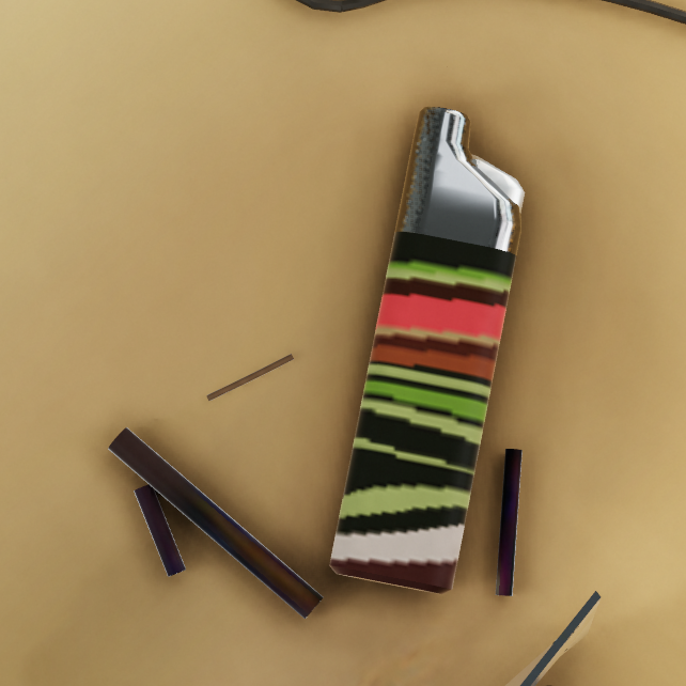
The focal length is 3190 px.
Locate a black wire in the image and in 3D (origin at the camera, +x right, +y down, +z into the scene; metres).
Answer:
(357, 2), at (0.003, -0.064, 0.600)

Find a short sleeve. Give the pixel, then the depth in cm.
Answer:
(146,498), 59.1 cm

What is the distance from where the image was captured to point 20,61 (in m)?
0.60

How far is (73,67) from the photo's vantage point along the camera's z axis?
1.976ft

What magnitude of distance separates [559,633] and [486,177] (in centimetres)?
8.5

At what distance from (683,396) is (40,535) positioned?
12.3cm

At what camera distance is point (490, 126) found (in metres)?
0.60

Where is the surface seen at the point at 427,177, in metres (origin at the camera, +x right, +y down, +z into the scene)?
(0.016, -0.030, 0.587)

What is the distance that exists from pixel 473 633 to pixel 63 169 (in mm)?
116

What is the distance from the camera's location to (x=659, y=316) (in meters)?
0.60

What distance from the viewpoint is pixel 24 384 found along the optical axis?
1.958ft

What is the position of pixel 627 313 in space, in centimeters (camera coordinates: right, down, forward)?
(5.3, -0.5, 59.7)

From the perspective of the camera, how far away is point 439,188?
0.59 m

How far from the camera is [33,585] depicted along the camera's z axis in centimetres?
59.3

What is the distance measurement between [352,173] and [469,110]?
2.5 centimetres

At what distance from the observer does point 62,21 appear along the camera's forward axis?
603 millimetres
